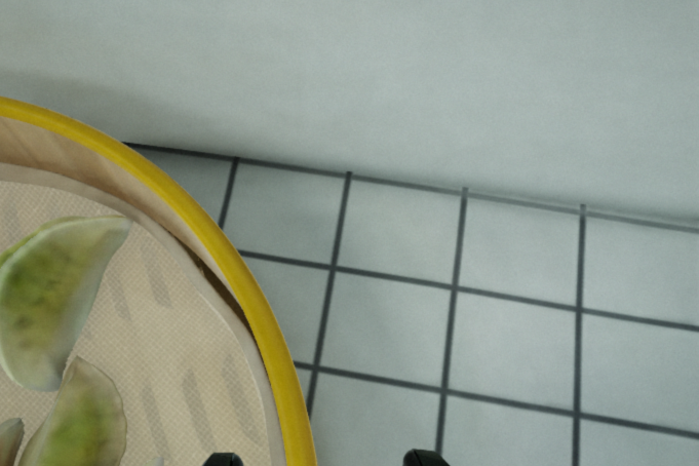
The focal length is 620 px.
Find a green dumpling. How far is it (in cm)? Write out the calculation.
Position in the image: (38, 309)
Edges: (4, 370), (74, 215)
Apparent size = sqrt((74 - 4)^2 + (370 - 215)^2) = 170 px
Physical size ≈ 5.0 cm
Depth = focal length * physical size / apparent size = 620 * 5.0 / 170 = 18.2 cm
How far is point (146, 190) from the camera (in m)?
0.189
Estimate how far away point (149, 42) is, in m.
0.200
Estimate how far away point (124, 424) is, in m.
0.191
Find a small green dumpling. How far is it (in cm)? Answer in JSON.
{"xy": [61, 459], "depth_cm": 17.6}
